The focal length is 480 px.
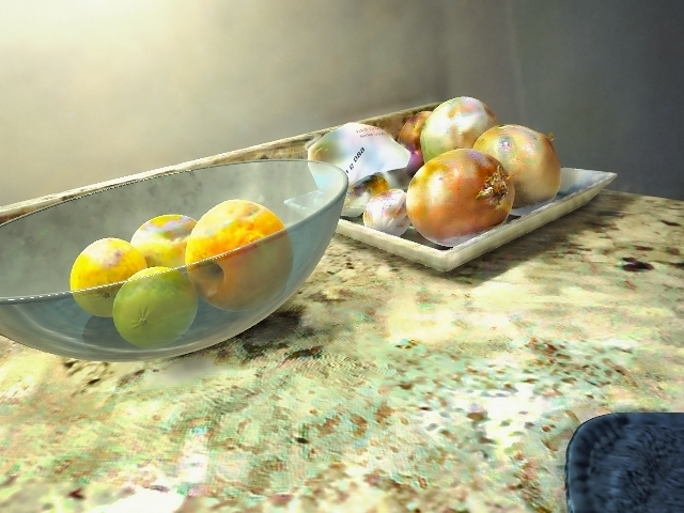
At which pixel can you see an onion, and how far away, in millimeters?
(477, 199), 407 millimeters

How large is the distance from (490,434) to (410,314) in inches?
5.18

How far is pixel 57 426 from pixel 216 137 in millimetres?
356

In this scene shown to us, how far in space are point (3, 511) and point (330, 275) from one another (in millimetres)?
289

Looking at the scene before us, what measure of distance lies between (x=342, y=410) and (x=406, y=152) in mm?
407

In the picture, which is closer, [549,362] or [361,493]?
[361,493]

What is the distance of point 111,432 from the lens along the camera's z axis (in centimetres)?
29.2

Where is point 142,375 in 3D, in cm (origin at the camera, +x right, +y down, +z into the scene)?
(-14.3, 8.5, 34.4)

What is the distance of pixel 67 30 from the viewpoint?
1.485ft

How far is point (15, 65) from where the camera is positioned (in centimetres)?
43.7

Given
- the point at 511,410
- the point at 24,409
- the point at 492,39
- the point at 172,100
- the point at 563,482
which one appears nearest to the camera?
the point at 563,482

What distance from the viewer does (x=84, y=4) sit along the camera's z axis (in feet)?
1.49

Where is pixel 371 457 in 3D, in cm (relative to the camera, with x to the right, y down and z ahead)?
(1.5, 10.4, 24.7)

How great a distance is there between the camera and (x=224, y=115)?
558mm

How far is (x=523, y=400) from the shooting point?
27.0 cm

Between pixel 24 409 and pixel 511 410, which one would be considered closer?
pixel 511 410

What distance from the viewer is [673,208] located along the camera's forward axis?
490 millimetres

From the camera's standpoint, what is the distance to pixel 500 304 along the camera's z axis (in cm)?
36.7
